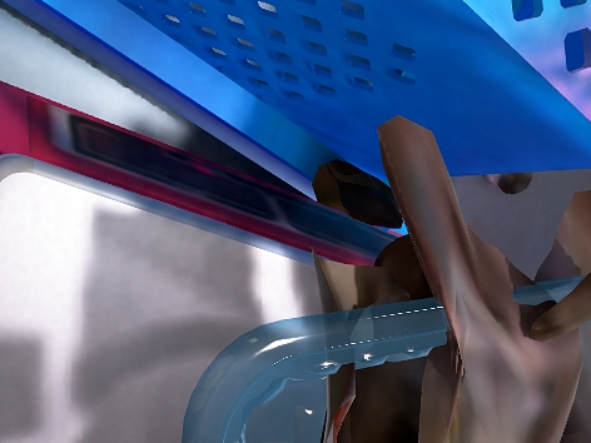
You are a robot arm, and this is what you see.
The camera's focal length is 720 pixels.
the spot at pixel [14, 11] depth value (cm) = 28.1
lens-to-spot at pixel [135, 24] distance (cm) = 27.1
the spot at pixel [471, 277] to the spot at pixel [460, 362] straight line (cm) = 1.7
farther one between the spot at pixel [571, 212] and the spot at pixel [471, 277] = spot at pixel [571, 212]
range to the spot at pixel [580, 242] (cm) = 18.3
